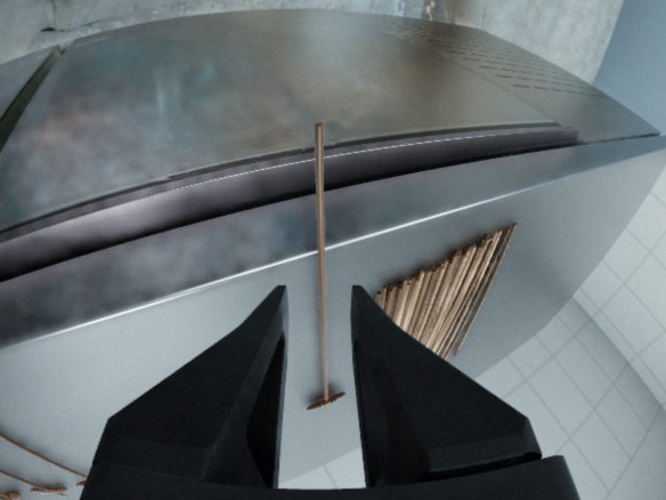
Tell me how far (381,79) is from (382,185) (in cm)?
20.0

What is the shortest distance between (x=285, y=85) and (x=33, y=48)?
721 mm

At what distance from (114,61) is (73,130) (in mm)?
207

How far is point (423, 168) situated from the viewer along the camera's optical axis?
23.1 centimetres

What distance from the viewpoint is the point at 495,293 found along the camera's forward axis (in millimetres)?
363

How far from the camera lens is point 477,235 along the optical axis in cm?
23.1

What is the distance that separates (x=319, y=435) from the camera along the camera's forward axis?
1.439ft

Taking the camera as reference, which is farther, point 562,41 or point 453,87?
point 562,41

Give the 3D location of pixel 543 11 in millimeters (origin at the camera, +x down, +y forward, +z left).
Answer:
(-1000, 1076, -879)

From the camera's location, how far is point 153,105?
254 millimetres

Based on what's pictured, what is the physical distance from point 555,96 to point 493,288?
0.370 meters

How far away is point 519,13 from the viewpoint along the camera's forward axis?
3.410 ft

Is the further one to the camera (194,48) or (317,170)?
(194,48)

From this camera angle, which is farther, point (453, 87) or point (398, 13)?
point (398, 13)

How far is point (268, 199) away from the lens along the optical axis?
0.187 metres

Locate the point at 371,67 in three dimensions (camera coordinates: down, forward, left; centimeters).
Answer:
(-20.6, 36.6, -4.3)

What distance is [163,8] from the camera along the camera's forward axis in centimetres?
61.1
